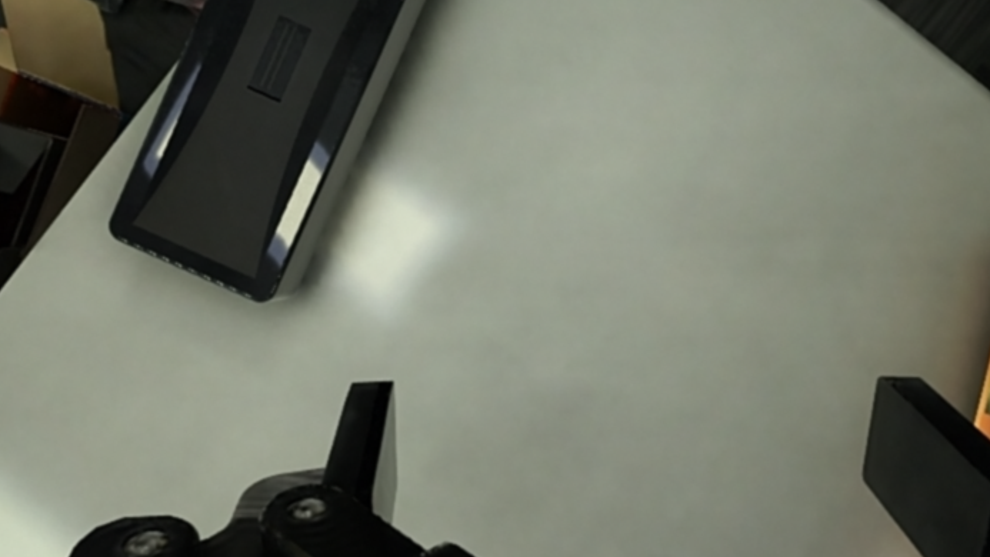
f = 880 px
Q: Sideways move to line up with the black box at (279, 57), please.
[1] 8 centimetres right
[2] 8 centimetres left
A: 2
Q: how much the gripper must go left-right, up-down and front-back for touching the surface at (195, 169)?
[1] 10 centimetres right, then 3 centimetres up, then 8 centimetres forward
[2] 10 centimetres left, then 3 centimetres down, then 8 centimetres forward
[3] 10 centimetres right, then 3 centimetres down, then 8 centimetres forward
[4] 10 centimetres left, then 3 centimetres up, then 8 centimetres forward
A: 4
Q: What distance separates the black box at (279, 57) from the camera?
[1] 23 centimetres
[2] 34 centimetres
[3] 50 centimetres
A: 1
